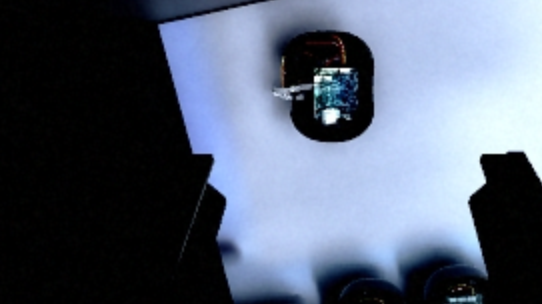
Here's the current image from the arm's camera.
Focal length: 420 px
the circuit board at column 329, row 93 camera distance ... 34.0 cm.
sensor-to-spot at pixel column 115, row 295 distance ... 9.6 cm.
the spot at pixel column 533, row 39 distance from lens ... 32.0 cm.
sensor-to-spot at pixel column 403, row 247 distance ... 39.2 cm.
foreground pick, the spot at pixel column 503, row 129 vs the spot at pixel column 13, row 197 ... The spot at pixel column 13, row 197.
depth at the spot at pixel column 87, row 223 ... 27.4 cm.
